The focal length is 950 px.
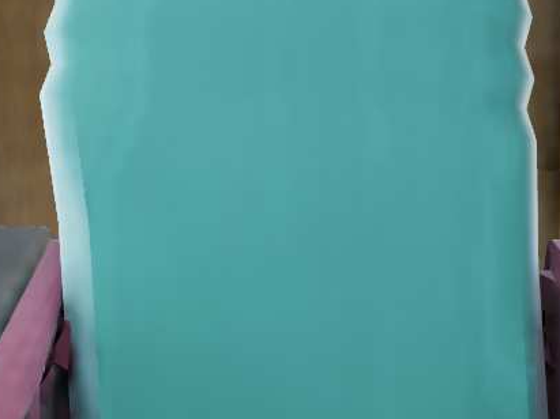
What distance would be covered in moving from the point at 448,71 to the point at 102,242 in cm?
2.3

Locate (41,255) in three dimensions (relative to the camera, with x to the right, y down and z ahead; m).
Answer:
(-0.016, 0.003, 0.065)

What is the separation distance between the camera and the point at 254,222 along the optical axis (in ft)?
0.184

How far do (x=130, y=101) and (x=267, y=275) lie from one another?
1.3cm

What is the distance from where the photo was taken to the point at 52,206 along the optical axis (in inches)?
6.30

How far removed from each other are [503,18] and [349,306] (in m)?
0.020

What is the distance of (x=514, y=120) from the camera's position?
0.195ft

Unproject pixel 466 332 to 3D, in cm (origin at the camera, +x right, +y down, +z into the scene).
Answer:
(1.1, 0.7, 5.8)

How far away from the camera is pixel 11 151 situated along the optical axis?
0.139 meters

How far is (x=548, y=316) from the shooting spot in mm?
71

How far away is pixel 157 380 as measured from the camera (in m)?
0.057

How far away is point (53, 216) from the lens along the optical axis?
0.528 feet

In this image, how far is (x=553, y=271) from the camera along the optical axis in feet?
0.225

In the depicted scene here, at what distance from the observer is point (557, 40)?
0.579ft

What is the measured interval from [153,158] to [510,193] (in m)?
0.022

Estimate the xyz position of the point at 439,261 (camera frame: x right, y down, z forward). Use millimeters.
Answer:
(10, 3, 57)
